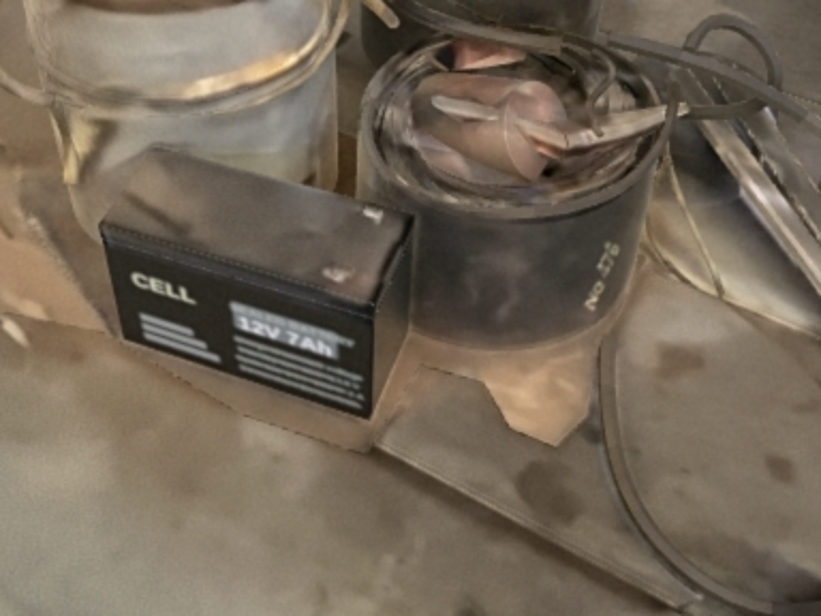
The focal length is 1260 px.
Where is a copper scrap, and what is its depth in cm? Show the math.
Location: (529, 116)
Edge pixels: (508, 174), (543, 83)
Size in the image = √((543 − 508)² + (174 − 83)²) = 97 px
Real size ≈ 5.3 cm
Distance from the camera = focal length × real size ÷ size in the image = 1260 × 5.3 ÷ 97 = 68.8 cm
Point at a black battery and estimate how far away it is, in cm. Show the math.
Location: (227, 283)
Edge pixels: (100, 221), (410, 323)
Size in the image = √((410 − 100)² + (323 − 221)²) = 326 px
Real size ≈ 17.0 cm
Distance from the camera = focal length × real size ÷ size in the image = 1260 × 17.0 ÷ 326 = 65.7 cm
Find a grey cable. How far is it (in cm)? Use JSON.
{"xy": [747, 82], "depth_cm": 61.3}
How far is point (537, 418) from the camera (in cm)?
65.2
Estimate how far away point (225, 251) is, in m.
0.617
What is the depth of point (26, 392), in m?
0.690
